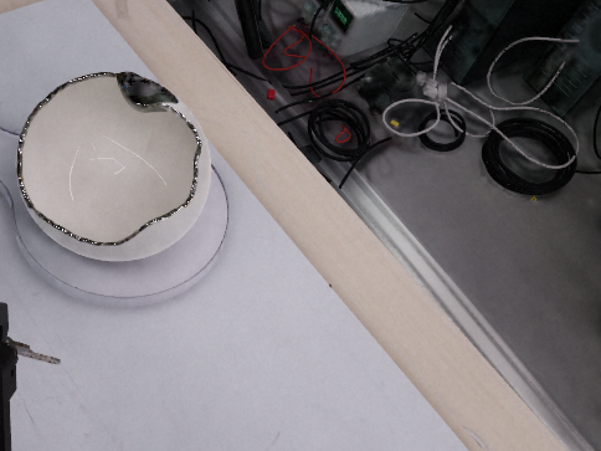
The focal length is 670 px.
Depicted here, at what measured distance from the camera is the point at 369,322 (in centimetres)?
56.9

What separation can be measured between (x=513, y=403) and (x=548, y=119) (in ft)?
4.129

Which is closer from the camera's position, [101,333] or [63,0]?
[101,333]

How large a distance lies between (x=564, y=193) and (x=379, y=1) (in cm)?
60.6

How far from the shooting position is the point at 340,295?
57.6 cm

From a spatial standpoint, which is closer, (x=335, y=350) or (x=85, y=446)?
(x=85, y=446)

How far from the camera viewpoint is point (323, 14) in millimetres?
1558

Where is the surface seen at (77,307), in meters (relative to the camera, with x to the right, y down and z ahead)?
(-0.163, 0.060, 0.490)

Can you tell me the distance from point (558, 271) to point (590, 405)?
28.6cm

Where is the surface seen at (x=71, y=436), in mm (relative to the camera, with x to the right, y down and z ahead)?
(-151, 140, 442)

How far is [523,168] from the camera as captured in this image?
155.7cm

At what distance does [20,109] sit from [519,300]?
106.3cm

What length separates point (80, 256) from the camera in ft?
1.632

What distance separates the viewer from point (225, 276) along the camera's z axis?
0.535 metres

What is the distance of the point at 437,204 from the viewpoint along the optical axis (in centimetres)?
143.0

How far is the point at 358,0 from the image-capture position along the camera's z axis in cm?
149.3

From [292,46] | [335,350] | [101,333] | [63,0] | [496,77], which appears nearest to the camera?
[101,333]

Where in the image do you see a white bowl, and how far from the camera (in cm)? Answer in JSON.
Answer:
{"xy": [88, 138], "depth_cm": 52.8}
